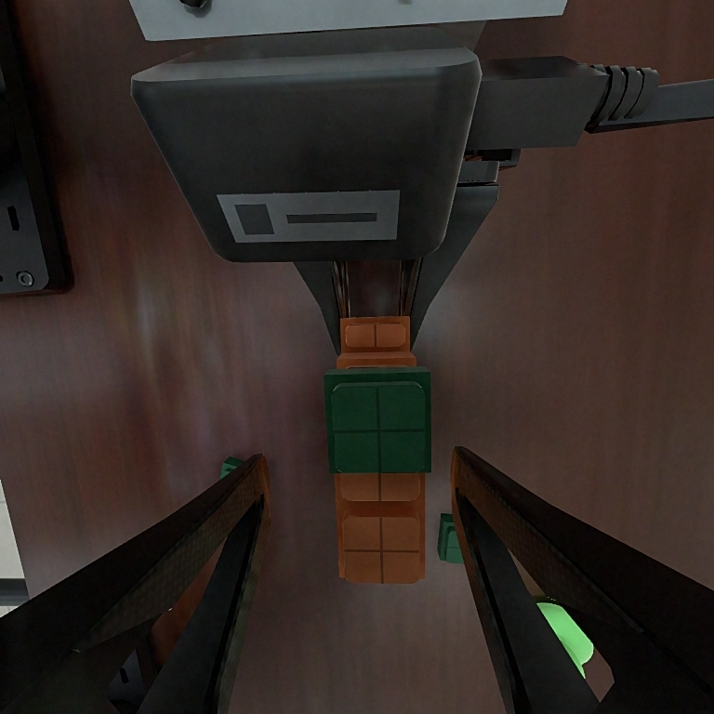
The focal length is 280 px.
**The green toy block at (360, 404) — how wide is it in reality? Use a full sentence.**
The estimated width of the green toy block at (360, 404) is 0.03 meters.

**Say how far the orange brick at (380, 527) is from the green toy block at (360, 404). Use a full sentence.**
The orange brick at (380, 527) and the green toy block at (360, 404) sit about 0.05 meters from each other.

